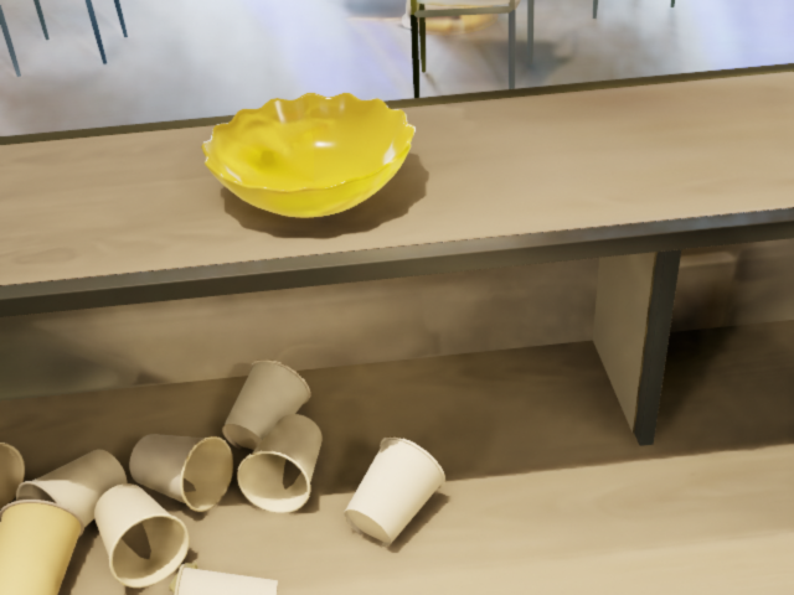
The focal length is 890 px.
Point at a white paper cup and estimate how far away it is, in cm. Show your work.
Position in the image: (137, 508)
Edge pixels: (95, 506), (174, 571)
Apparent span = sqrt((174 - 95)**2 + (571 - 506)**2) = 102 px
True span ~ 10.2 cm
Distance = focal length * true span / apparent span = 890 * 10.2 / 102 = 89.0 cm
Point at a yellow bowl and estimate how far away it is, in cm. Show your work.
Position in the image: (290, 153)
Edge pixels: (205, 154), (406, 154)
Apparent span = 406 - 205 = 201 px
True span ~ 18.6 cm
Distance = focal length * true span / apparent span = 890 * 18.6 / 201 = 82.4 cm
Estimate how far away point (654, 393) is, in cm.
90.4
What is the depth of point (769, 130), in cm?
87.4
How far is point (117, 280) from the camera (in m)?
0.732
